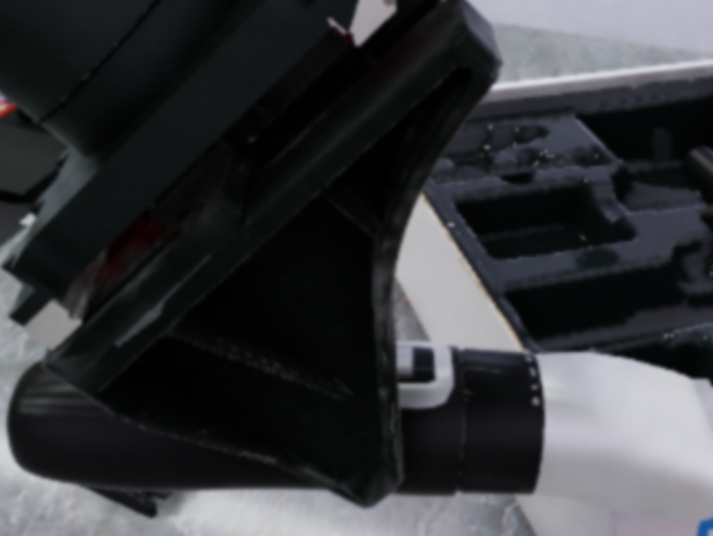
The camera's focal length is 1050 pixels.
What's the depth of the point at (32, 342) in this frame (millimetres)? I'd say 456 mm.
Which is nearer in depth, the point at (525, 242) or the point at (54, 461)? The closer one is the point at (54, 461).
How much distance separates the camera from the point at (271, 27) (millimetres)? Approximately 166 mm.
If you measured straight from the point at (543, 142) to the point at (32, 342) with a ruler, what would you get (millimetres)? 246 mm or so.
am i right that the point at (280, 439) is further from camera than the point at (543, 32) No.
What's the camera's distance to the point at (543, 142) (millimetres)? Roughly 492 mm.
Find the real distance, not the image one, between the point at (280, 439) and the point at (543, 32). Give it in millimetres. Straight line: 578 mm.
